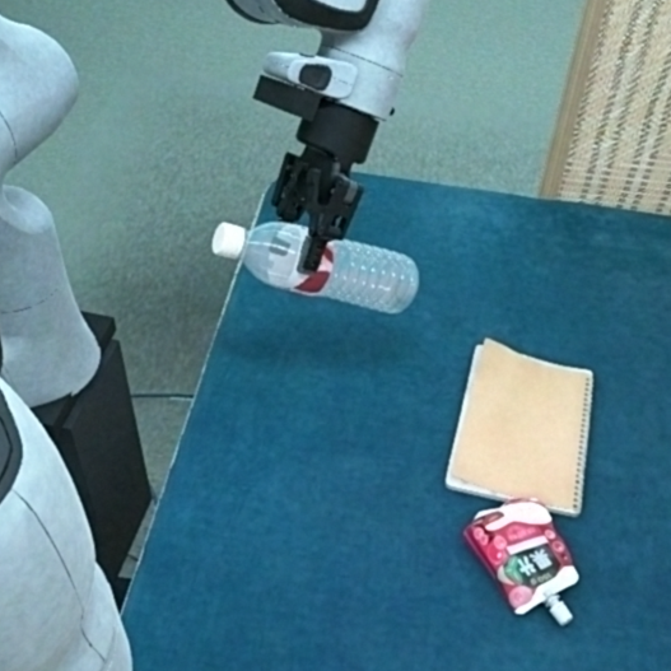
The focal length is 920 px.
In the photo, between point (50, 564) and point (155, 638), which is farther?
point (155, 638)

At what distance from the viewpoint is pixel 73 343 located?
3.445 feet

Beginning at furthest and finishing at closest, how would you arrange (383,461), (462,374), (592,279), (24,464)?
1. (592,279)
2. (462,374)
3. (383,461)
4. (24,464)

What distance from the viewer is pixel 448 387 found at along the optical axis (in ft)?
3.662

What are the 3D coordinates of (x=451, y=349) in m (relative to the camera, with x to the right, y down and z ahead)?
(0.147, 0.018, 1.158)

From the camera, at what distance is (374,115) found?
2.914ft

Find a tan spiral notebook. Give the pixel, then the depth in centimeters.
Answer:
[499,451], 104.4 centimeters

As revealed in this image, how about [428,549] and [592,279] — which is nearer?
[428,549]

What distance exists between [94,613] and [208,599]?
0.610 m

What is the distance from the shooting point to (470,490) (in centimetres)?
101.1

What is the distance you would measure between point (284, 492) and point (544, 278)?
48.8cm

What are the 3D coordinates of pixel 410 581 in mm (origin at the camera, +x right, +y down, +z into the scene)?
(77, 251, 943)

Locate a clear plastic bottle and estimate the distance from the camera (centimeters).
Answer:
(383, 275), 97.0 centimeters

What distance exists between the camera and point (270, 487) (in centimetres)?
101.5

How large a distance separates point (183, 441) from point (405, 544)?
0.277 metres

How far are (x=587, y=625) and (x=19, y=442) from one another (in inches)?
30.49

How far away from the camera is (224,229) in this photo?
90.2 centimetres

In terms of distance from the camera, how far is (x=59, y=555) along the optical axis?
0.946 ft

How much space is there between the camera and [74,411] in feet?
3.542
